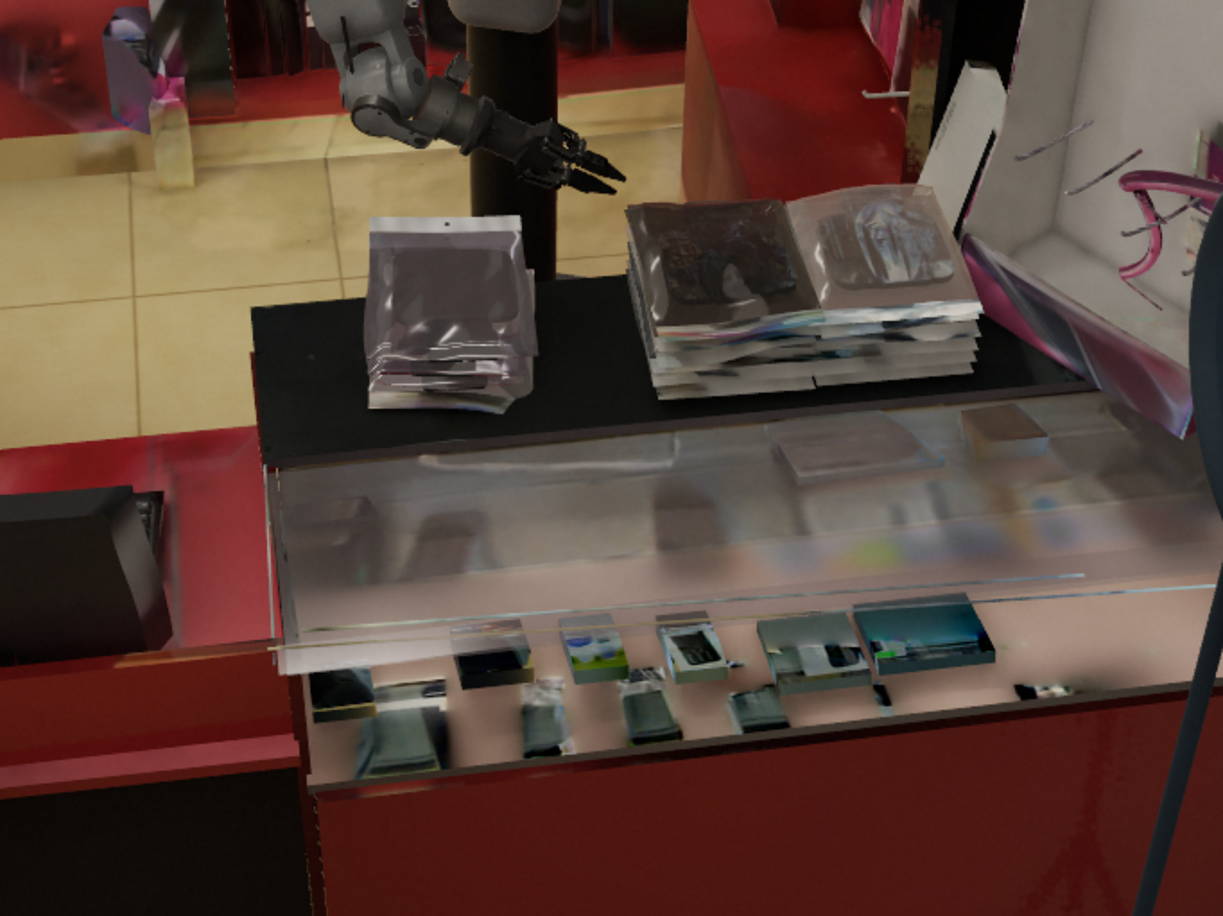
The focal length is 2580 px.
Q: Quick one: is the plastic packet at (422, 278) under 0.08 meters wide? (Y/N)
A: N.
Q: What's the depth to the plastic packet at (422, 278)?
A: 2.97 meters.
